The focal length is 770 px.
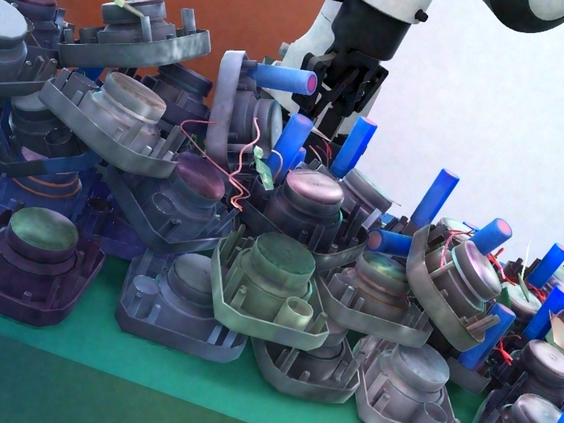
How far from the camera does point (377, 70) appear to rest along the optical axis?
88.5 cm

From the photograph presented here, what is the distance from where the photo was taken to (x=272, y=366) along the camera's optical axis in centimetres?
60.1

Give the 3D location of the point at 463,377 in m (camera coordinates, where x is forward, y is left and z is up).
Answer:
(0.679, -0.160, -0.146)

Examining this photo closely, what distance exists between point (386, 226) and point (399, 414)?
202 mm

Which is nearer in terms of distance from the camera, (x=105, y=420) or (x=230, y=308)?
(x=105, y=420)

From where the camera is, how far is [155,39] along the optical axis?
632mm

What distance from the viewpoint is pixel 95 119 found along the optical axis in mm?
579

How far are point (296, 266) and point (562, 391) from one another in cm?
33.7

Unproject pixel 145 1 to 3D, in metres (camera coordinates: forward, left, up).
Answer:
(0.628, 0.111, 0.170)

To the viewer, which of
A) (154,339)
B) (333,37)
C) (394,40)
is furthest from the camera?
(333,37)

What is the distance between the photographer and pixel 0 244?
0.564m

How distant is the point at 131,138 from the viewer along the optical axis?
56.6 cm

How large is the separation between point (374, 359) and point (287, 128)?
0.215 m

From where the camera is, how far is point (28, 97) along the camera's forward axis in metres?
0.632

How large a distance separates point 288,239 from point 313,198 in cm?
4.8

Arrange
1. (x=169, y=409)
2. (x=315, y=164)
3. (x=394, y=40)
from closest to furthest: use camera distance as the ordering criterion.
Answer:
1. (x=169, y=409)
2. (x=315, y=164)
3. (x=394, y=40)

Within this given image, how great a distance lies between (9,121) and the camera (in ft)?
2.129

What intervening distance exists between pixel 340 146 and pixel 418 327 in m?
0.506

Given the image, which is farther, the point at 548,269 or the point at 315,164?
the point at 548,269

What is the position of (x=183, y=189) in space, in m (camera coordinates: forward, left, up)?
(0.606, 0.077, 0.018)

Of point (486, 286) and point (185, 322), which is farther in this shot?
point (486, 286)

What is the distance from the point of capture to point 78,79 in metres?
0.598

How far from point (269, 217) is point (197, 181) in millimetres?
78
